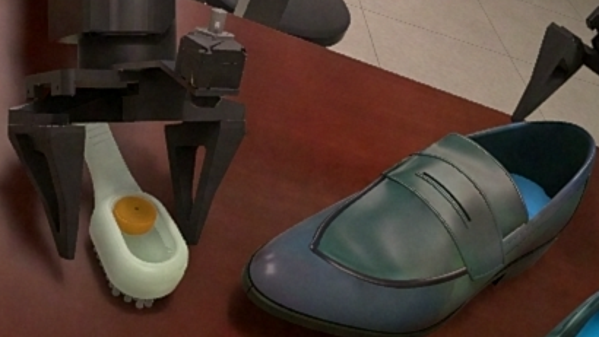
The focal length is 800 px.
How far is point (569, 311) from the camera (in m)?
0.60
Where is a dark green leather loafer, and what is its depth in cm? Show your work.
Position in the image: (498, 183)
Edge pixels: (390, 167), (470, 299)
Size in pixels = √((470 - 390)² + (299 - 167)²) = 154 px
Real size ≈ 10.0 cm
Distance = focal length · real size / size in pixels = 800 · 10.0 / 154 = 51.9 cm
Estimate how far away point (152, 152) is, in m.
0.56
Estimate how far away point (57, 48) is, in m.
0.62
